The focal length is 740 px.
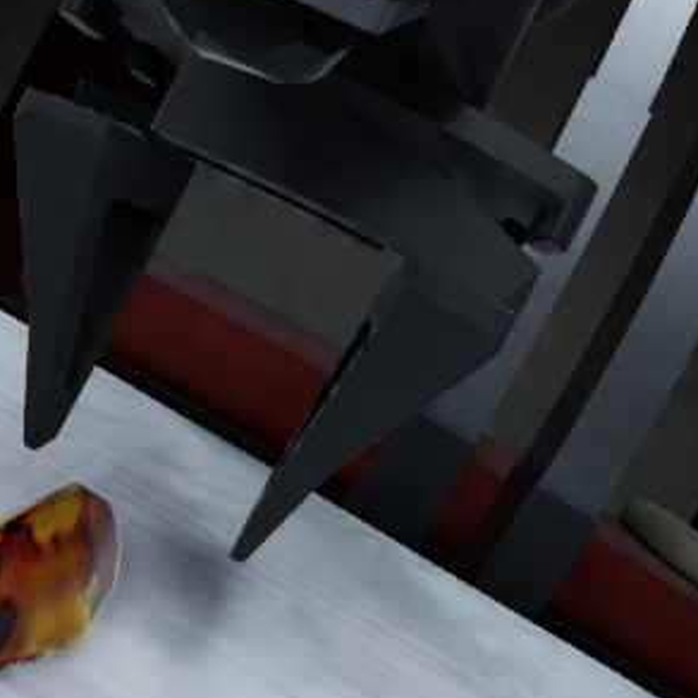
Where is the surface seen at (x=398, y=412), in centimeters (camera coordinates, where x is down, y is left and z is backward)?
(1.1, -0.9, -13.2)

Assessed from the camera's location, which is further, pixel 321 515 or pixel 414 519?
pixel 414 519

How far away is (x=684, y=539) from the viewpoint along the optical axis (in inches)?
68.63

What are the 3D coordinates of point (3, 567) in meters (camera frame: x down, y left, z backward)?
(0.041, 0.065, -0.125)

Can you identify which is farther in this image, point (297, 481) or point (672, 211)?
point (672, 211)

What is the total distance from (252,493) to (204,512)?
62mm

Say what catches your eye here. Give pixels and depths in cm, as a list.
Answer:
- faceted amber-brown chunk (3, 574): 12.5 cm

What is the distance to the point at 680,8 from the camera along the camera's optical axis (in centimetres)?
44.2

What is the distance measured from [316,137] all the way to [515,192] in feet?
0.134

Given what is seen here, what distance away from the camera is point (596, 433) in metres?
0.448

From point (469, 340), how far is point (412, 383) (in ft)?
0.043

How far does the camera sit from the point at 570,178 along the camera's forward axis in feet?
0.396

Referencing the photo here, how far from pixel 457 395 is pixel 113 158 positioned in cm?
35.0

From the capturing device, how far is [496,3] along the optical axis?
130 millimetres

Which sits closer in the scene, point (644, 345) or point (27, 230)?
point (27, 230)

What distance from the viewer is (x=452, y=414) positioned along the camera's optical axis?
45.4cm

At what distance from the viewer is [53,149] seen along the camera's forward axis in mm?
121

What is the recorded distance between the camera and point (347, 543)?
0.354 m
